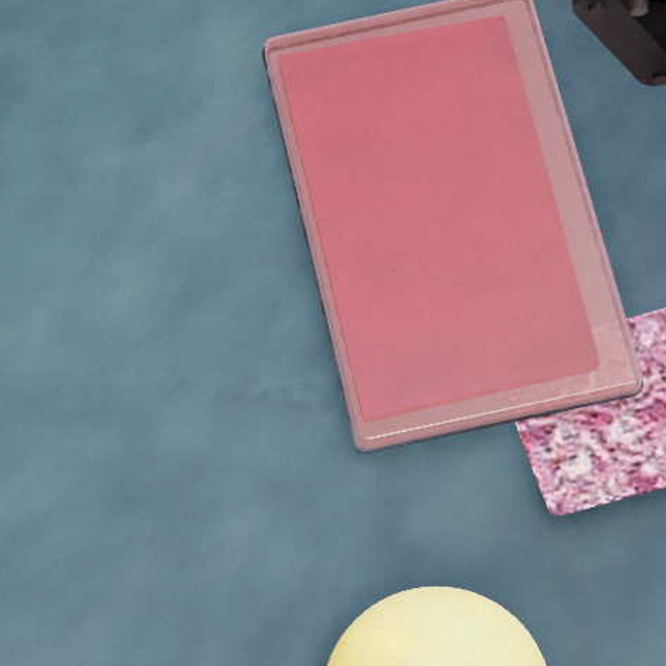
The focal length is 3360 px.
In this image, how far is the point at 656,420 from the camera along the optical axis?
3.186ft

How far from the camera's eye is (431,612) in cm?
89.1

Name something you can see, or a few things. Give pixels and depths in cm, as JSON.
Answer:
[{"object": "red card case", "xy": [417, 104], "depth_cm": 100.3}]

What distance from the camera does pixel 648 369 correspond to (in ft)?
3.212

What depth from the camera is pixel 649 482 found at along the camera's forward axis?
3.149 feet

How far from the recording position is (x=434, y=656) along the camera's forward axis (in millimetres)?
881

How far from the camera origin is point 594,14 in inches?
33.79

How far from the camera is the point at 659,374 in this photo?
978 millimetres
